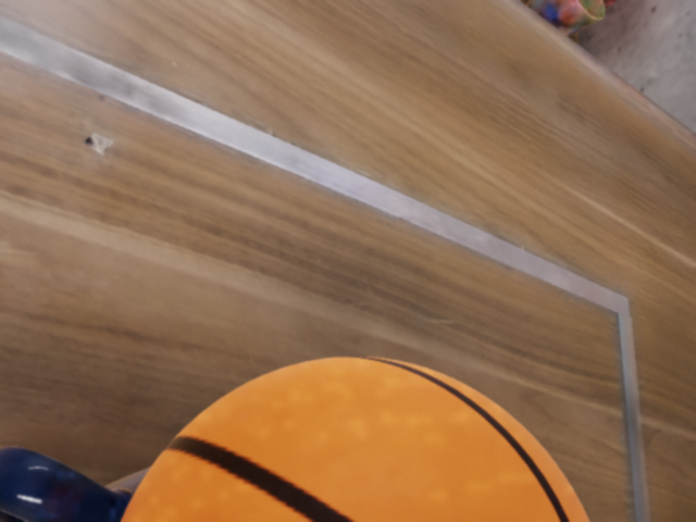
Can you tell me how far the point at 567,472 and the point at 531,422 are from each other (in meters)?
0.044

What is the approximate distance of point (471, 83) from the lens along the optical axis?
0.516m

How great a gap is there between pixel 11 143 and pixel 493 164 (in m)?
0.329

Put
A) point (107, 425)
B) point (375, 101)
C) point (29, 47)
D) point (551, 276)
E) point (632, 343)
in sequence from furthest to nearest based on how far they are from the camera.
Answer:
point (632, 343)
point (551, 276)
point (375, 101)
point (29, 47)
point (107, 425)

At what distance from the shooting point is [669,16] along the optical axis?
90.9 cm

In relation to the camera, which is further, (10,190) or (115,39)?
(115,39)

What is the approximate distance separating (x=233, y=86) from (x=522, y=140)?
0.257 metres

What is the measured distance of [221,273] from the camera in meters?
0.337

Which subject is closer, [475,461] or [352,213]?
[475,461]

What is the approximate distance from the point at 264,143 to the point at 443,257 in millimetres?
140

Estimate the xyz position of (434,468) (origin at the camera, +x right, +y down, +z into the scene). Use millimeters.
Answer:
(16, 38, 124)

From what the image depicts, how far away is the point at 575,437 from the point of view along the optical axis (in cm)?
46.6

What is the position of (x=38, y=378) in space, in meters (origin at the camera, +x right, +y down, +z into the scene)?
(-0.125, 0.048, 0.273)

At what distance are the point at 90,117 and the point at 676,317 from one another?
513mm

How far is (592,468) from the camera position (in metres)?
0.467

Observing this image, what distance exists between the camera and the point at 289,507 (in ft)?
0.388

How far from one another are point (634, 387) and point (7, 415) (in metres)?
0.445

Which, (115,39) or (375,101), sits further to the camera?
(375,101)

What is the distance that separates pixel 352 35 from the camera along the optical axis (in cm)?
45.0

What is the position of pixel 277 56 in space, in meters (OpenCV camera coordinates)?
(-0.042, -0.123, 0.404)

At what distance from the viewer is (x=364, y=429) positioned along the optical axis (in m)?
0.129

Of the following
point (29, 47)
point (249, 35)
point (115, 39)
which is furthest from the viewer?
point (249, 35)

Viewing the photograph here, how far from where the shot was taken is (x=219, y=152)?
1.175 ft
